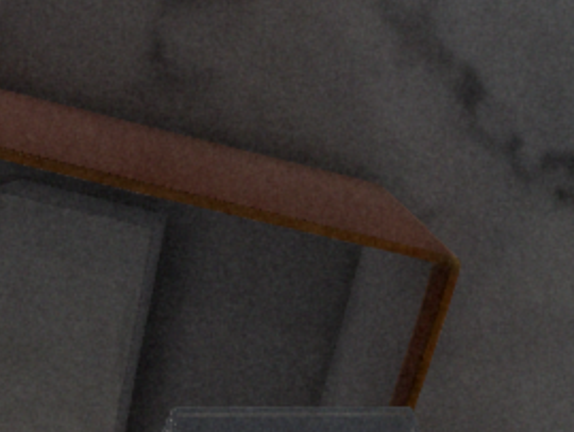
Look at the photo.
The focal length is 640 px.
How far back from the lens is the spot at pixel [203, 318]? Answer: 249 mm
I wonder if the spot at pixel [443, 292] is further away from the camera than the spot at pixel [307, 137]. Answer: no
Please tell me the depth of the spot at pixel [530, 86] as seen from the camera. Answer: 239 mm
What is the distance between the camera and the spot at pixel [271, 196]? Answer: 151 mm
